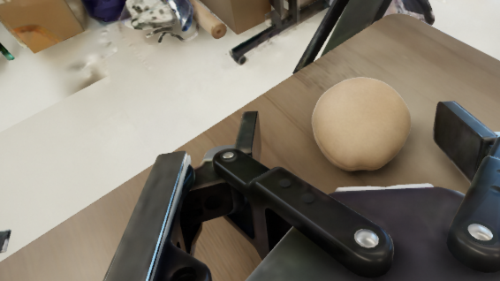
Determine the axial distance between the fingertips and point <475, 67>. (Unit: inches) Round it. Roughly 2 inches
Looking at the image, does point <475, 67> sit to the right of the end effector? Yes
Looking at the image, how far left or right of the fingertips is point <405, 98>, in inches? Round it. 2 inches right
